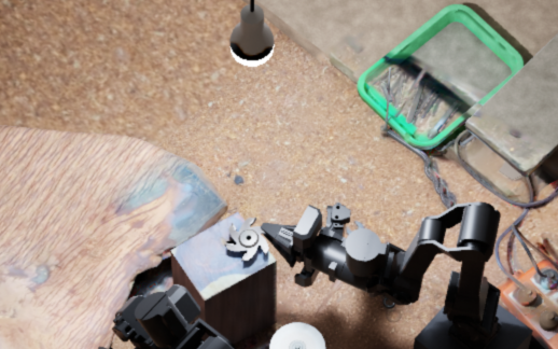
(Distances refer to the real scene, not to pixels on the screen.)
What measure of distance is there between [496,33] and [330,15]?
0.300m

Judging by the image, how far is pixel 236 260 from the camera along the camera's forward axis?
4293 millimetres

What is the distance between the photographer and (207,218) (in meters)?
4.424

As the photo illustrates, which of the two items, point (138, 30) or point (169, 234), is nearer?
point (169, 234)

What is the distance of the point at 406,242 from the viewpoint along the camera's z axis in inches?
179.47

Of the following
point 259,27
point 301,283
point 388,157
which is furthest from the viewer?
point 388,157

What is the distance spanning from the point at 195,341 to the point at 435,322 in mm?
640

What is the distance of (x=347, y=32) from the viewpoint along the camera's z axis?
185.59 inches

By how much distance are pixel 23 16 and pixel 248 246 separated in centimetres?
73.8

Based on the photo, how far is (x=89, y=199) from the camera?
441.0 cm

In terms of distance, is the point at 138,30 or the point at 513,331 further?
the point at 138,30

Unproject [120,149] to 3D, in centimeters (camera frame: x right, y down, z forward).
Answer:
(-26.8, -4.3, 444.5)

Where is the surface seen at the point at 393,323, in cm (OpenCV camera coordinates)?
(19.5, 25.4, 447.9)

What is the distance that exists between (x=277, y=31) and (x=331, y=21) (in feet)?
0.334

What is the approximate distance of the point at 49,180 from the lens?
4.434m

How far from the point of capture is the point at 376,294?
14.011ft

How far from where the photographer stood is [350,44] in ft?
15.430
